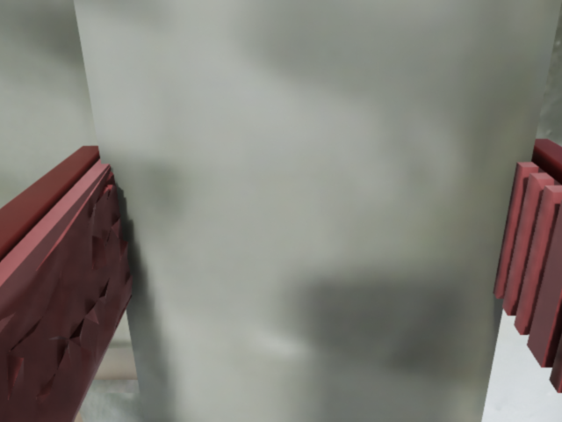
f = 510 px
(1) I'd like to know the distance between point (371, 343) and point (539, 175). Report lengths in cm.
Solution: Close to 3.4 centimeters.
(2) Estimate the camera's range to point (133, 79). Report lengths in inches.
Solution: Depth: 2.5 inches.
